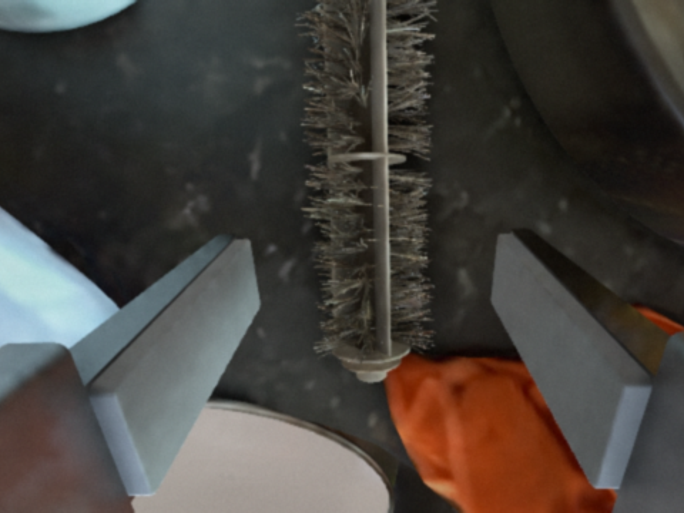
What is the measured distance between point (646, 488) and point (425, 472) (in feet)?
0.459

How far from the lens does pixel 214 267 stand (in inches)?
2.92

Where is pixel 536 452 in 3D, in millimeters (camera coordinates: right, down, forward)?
(74, 74, 138)

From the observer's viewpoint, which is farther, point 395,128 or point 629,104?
point 395,128

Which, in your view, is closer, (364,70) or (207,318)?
(207,318)

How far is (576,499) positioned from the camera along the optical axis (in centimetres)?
13.2

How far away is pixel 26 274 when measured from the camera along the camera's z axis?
0.096 meters

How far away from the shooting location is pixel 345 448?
0.190m

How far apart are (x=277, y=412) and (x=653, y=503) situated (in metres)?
0.160

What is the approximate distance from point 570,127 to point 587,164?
0.059 ft

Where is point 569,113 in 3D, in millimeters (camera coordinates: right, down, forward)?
(79, -50, 125)

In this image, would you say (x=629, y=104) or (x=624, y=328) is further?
(x=629, y=104)

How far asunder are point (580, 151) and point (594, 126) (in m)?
0.020

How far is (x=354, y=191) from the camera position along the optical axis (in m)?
0.142

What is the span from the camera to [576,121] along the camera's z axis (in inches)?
4.91

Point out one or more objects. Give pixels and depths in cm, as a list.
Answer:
- dark grey bristle brush (369,358): 14.0 cm

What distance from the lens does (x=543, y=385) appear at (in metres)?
0.059

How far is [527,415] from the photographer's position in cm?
14.4
